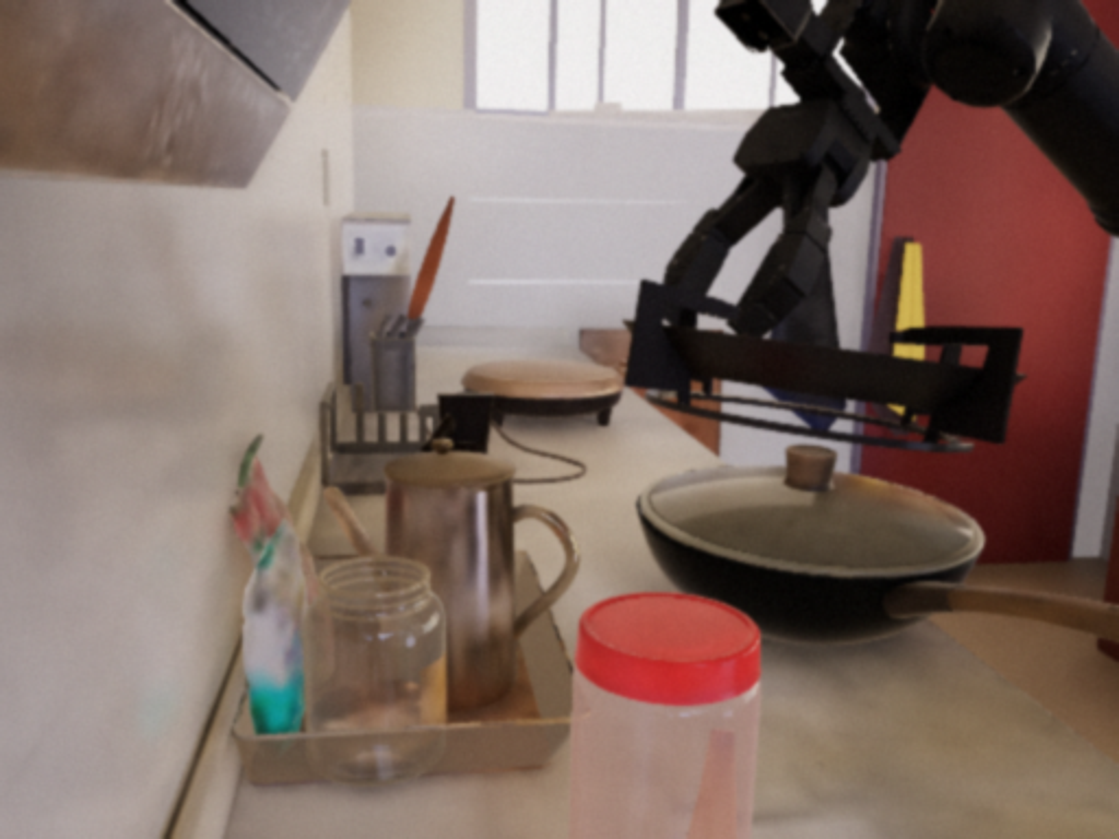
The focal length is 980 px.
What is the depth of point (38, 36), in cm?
12.2
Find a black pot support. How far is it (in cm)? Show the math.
Pixel: (973, 407)
Endpoints: (629, 346), (1011, 395)
Size in the image = √((1011 - 629)² + (395 - 346)²) = 385 px
Physical size ≈ 19.8 cm
Distance = focal length × physical size / size in the image = 980 × 19.8 / 385 = 50.4 cm
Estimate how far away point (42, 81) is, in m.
0.131
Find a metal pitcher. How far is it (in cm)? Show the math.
Pixel: (440, 521)
Endpoints: (480, 487), (484, 707)
Size in the image = √((484 - 480)² + (707 - 487)²) = 220 px
Physical size ≈ 17.8 cm
Distance = focal length × physical size / size in the image = 980 × 17.8 / 220 = 79.3 cm
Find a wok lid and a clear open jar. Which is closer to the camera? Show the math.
Wok lid: pixel (899, 534), depth ≈ 86.9 cm
Clear open jar: pixel (381, 625), depth ≈ 65.0 cm
Compare the depths: 65.0 < 86.9
Closer to the camera: clear open jar
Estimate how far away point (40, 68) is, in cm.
12.8
